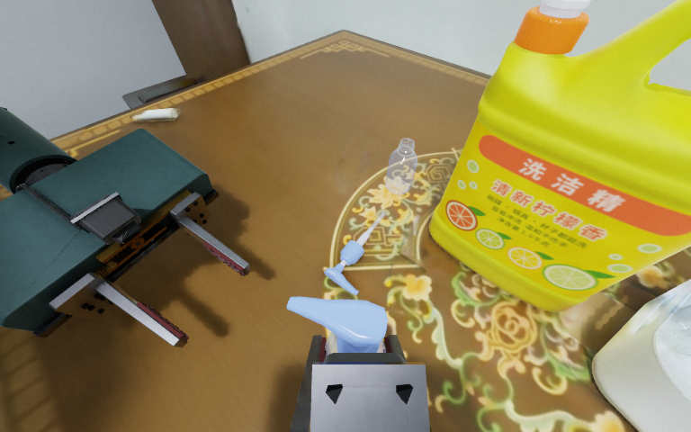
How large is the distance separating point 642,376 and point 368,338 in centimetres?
21.6

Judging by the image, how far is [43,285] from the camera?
159mm

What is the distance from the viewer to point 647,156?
0.129 meters

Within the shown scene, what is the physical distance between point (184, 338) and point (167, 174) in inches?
5.15

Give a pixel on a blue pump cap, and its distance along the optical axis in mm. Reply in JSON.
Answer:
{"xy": [350, 317], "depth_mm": 97}

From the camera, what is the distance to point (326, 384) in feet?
0.198

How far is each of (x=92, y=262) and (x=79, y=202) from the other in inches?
1.87

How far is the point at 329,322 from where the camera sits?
0.315 ft

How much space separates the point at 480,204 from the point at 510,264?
6.4 centimetres

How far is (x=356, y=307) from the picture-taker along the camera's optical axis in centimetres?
9.9

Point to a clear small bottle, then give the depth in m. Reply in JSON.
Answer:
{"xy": [400, 185], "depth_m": 0.327}

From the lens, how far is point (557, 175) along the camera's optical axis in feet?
0.530

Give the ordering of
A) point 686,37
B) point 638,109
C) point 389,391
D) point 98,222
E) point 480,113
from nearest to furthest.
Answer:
point 389,391 < point 686,37 < point 638,109 < point 98,222 < point 480,113

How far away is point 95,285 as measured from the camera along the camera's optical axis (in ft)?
0.569

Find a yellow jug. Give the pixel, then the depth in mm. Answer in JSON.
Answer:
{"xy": [548, 168], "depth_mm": 163}

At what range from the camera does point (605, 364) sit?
0.203m

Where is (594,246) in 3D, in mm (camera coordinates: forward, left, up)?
(173, -167, -20)

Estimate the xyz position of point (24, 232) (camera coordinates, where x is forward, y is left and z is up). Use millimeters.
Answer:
(170, 212, -11)

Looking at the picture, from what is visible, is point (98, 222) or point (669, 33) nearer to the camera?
point (669, 33)

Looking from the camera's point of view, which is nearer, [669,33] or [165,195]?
[669,33]

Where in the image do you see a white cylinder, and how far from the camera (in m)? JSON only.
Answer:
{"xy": [159, 114], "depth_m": 0.447}
